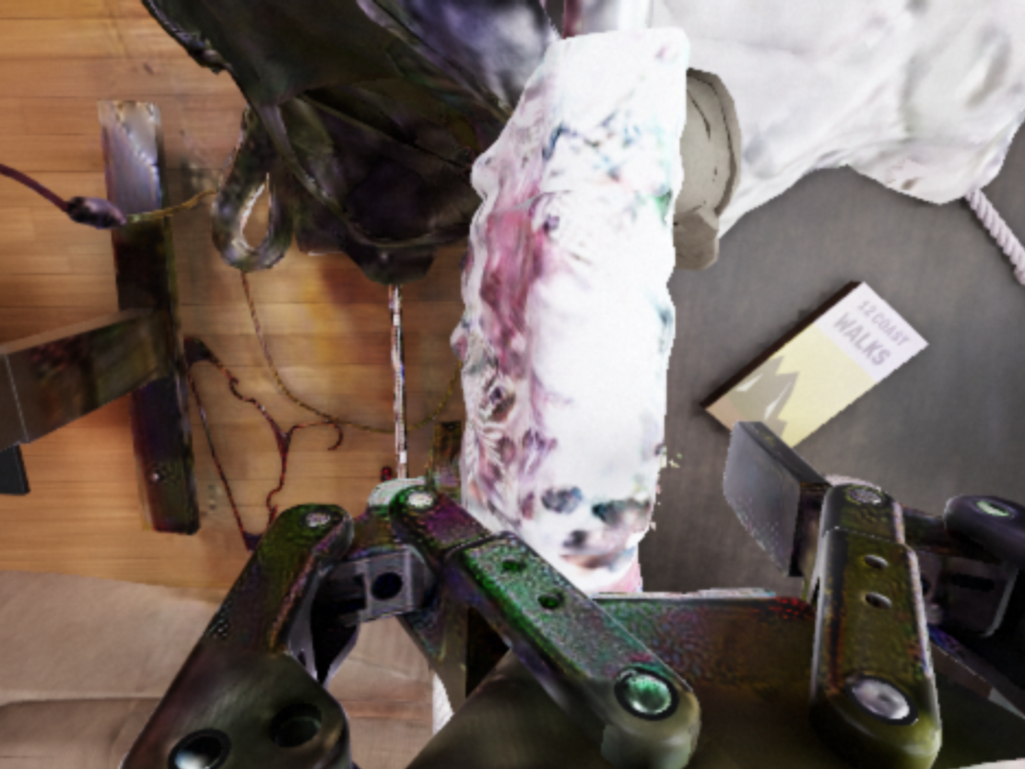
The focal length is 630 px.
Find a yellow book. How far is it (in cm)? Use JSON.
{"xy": [768, 389], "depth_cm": 58.4}
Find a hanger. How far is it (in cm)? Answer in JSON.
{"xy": [193, 352], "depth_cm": 105.1}
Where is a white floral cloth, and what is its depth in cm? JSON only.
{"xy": [571, 368], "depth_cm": 16.3}
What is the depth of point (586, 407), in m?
0.17
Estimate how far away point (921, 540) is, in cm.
11.0
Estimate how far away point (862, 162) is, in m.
0.54
